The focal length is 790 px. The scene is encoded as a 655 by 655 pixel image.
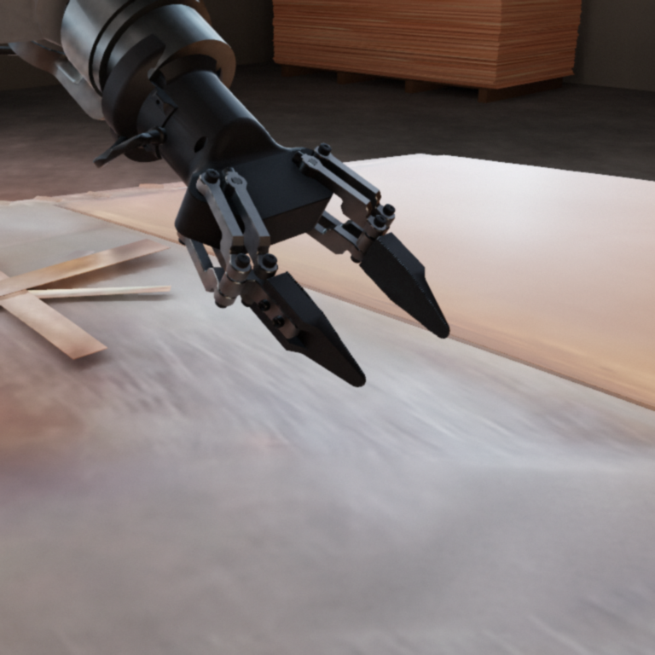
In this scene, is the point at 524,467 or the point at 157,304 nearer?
the point at 524,467

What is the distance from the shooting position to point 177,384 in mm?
520

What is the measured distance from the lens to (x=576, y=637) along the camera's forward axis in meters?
0.33

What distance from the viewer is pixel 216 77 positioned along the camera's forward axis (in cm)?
40.5

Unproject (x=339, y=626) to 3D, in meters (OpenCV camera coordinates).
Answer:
(0.005, 0.125, 0.330)

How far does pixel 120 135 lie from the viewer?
40.8 centimetres

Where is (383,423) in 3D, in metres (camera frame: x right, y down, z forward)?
(0.034, 0.058, 0.476)

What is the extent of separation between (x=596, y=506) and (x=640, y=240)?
0.50 m

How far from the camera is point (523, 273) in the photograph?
71.1cm

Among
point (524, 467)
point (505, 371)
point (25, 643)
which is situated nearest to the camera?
point (25, 643)

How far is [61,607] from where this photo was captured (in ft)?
1.11

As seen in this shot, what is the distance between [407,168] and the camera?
1.31 m

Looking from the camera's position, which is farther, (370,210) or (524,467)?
(524,467)

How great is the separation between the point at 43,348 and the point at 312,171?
0.28m

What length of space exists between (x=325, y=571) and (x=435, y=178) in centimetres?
92.7

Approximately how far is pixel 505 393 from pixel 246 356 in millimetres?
180

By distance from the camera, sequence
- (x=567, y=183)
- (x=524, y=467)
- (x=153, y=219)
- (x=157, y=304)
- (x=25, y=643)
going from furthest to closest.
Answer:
(x=567, y=183) → (x=153, y=219) → (x=157, y=304) → (x=524, y=467) → (x=25, y=643)

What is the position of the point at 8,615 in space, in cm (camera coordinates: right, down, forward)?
(-13.6, 12.3, 33.5)

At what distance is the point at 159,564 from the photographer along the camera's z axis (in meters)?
0.36

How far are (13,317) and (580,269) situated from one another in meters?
0.49

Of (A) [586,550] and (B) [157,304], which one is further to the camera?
(B) [157,304]

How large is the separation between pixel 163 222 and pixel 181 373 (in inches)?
14.76

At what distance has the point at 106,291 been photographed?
654 millimetres
